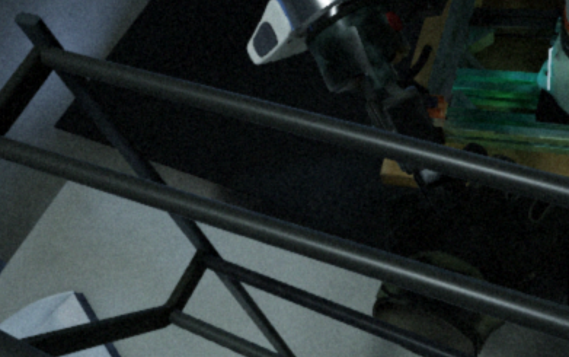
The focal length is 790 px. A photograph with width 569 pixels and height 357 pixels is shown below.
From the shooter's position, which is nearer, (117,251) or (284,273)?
(284,273)

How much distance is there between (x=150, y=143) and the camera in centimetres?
237.5

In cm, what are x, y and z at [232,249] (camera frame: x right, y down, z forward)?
(-6.9, 9.3, 104.2)

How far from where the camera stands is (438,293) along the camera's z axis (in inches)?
9.27

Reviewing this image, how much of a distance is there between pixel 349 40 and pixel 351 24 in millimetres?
13

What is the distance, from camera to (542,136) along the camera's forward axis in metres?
1.119

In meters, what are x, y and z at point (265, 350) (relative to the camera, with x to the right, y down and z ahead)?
(-0.011, 0.098, 0.458)

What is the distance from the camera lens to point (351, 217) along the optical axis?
2030 millimetres

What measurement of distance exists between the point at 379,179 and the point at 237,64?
65.5 cm

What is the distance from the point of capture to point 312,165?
2157mm

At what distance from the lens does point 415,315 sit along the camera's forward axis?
60.4 centimetres

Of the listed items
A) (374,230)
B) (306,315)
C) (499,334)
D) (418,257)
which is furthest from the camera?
(374,230)

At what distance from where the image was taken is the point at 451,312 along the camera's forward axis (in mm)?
563

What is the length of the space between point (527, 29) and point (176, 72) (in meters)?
1.477

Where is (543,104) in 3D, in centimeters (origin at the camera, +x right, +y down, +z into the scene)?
(36.6, -10.5, 112.5)

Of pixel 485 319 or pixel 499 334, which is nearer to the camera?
pixel 485 319

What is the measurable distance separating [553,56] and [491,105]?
0.532ft

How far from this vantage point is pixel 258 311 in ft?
1.897

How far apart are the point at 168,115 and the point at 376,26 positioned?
6.078 ft

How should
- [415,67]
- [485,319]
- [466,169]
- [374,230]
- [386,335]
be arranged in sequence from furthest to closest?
[374,230]
[415,67]
[485,319]
[386,335]
[466,169]

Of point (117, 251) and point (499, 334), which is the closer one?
point (499, 334)

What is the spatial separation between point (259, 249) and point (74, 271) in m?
0.270

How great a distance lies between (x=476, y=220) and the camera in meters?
0.615
